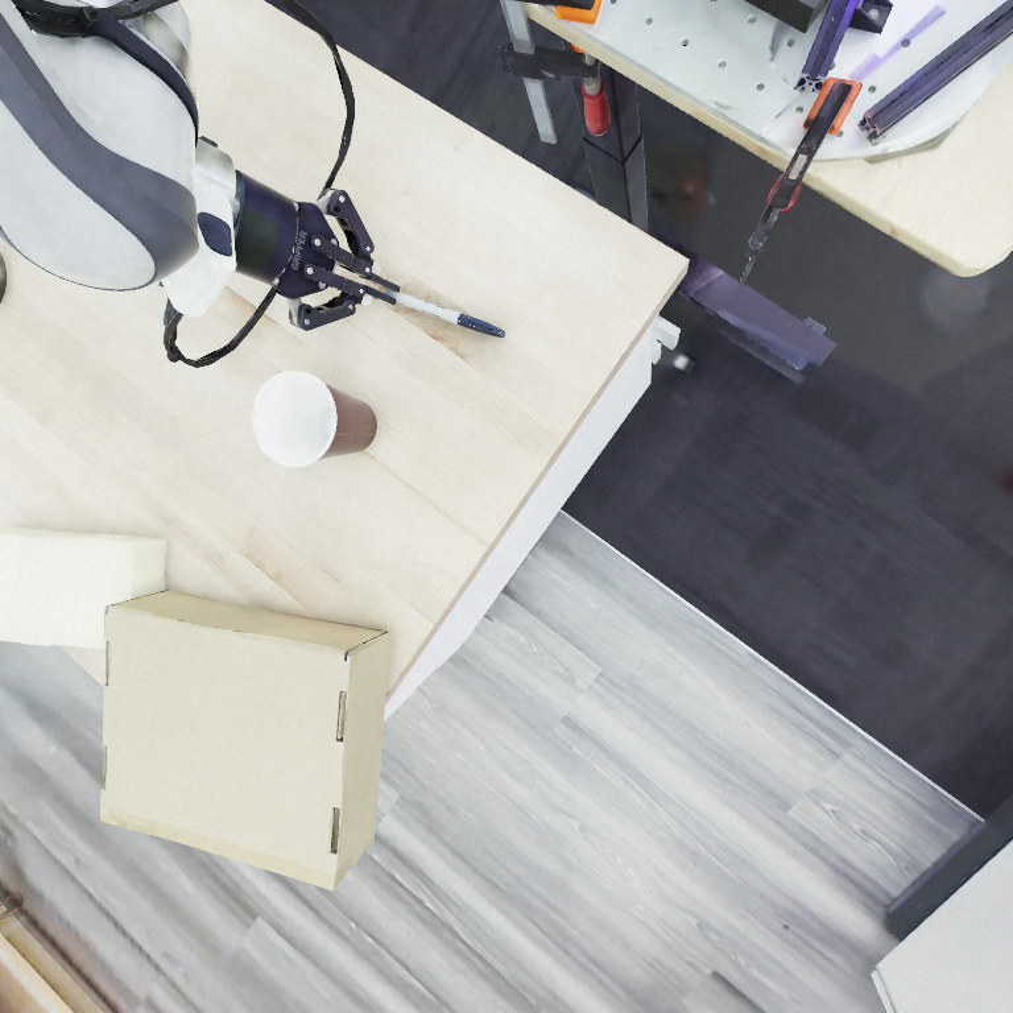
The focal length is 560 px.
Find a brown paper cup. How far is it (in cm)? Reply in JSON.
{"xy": [284, 422], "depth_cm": 56.6}
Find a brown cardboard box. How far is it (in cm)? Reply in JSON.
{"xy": [252, 756], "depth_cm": 58.3}
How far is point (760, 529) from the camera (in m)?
1.340
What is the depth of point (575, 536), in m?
1.450
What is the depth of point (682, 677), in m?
1.409
